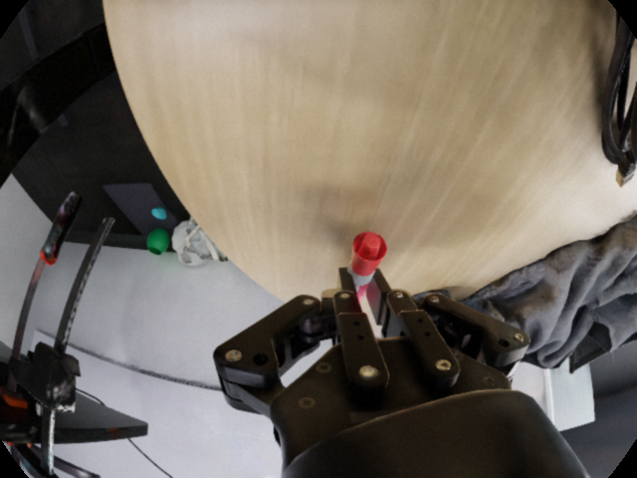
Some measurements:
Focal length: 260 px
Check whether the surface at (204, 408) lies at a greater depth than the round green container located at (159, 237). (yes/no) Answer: No.
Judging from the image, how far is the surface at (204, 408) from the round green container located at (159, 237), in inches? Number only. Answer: 39.4
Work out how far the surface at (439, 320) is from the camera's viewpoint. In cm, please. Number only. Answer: 12.5
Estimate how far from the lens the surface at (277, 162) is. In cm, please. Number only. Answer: 11.2
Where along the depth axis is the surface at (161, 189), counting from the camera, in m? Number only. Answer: 1.159
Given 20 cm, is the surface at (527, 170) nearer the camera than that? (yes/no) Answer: Yes.
